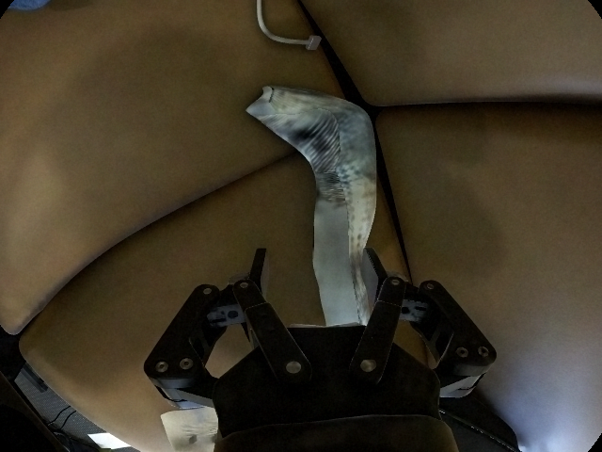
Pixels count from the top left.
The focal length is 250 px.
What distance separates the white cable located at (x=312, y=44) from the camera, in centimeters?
17.9 cm
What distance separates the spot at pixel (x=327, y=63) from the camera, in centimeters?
21.3 cm
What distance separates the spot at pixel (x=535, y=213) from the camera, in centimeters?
9.0 cm
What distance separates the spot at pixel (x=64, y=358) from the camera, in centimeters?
15.7 cm
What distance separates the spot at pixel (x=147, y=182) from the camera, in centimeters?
16.8 cm
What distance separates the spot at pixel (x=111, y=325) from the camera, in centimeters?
17.1 cm
